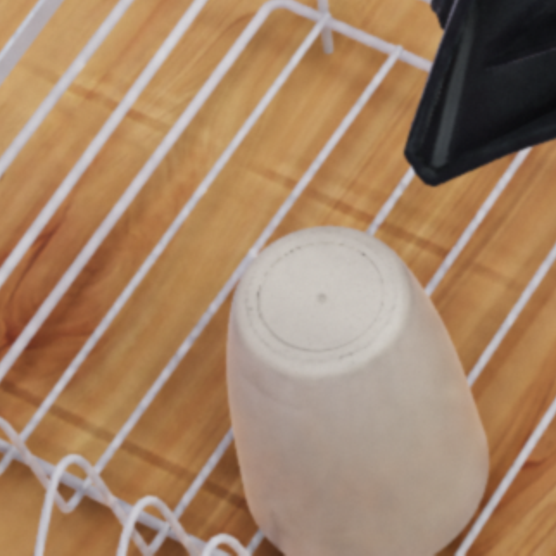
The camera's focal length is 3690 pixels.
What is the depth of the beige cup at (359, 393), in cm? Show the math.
Physical span ≈ 7.2 cm
Opposite edges: (231, 419), (464, 372)
Apparent span = √((464 - 231)² + (419 - 372)²) = 238 px
Depth = focal length × physical span / apparent span = 3690 × 7.2 / 238 = 111.6 cm
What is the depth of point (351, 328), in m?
1.081
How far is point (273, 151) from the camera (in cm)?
127.7
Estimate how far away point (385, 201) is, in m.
1.260
